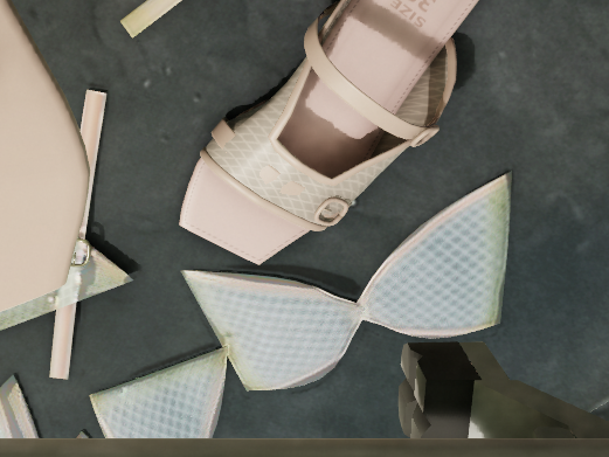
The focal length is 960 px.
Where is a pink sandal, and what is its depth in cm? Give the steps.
Location: (275, 180)
Edges: (303, 47), (409, 146)
Size in the image = sqrt((409 - 303)^2 + (146 - 47)^2) = 145 px
Real size: about 8.5 cm
Distance = focal length * real size / size in the image = 960 * 8.5 / 145 = 56.3 cm
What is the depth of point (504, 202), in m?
0.608
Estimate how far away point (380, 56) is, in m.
0.574
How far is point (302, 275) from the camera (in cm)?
62.6
